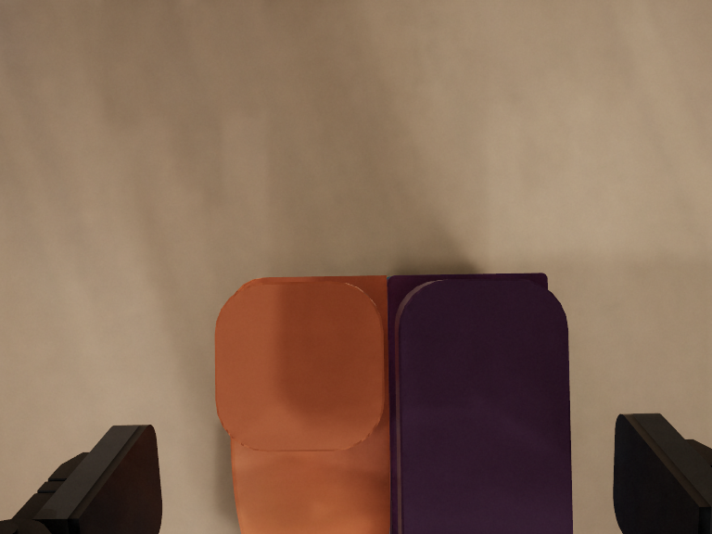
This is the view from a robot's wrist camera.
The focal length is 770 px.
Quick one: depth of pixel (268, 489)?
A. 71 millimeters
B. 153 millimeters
B

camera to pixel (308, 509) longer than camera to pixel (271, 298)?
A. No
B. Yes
B

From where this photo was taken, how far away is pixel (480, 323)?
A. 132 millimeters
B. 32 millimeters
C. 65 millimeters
A

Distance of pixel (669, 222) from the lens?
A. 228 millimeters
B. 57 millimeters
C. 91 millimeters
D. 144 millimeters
A

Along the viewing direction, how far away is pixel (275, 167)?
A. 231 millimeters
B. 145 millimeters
A

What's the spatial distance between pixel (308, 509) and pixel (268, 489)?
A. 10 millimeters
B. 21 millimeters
A

